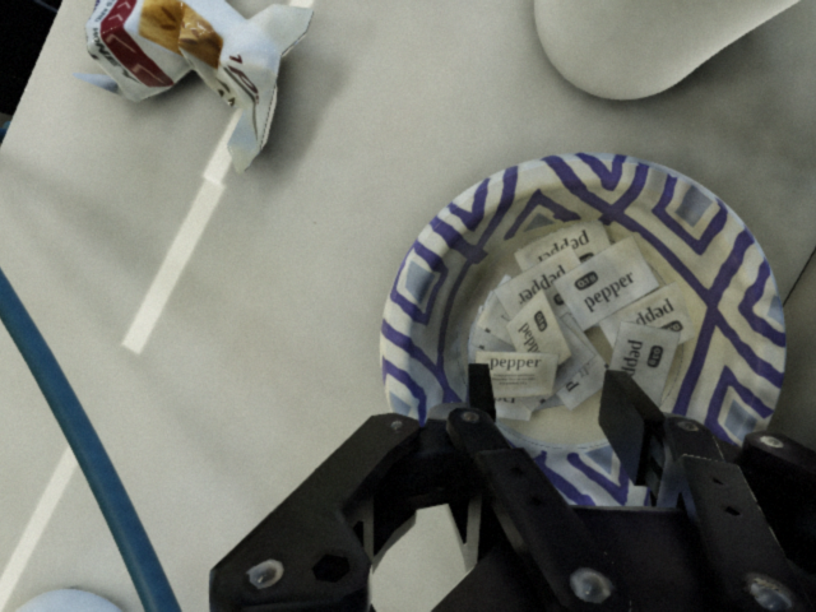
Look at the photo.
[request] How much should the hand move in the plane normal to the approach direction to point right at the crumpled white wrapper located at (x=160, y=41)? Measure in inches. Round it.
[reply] It's 6 inches to the left and 5 inches up.
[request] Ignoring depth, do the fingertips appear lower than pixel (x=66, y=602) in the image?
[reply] No.
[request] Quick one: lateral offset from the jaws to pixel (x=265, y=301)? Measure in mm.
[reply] 119 millimeters to the left or so.
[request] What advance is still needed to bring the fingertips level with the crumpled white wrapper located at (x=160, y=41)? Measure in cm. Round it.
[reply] Around 5 centimeters to go.
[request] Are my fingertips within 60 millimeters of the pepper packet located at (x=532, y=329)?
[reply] yes
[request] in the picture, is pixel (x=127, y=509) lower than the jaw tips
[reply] Yes.
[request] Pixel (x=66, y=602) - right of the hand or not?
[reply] no
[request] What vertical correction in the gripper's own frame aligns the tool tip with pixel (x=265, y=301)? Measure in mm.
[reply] The gripper's vertical error to pixel (x=265, y=301), expressed in its own frame, is 20 millimeters up.
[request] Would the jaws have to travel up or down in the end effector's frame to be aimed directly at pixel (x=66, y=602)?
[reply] In gripper coordinates, the vertical direction toward pixel (x=66, y=602) is down.
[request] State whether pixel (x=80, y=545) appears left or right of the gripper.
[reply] Easy: left.
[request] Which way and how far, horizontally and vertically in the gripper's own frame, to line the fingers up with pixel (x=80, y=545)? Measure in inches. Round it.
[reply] Aligning the claw with pixel (x=80, y=545) in the tool frame takes 9 inches to the left and 4 inches down.
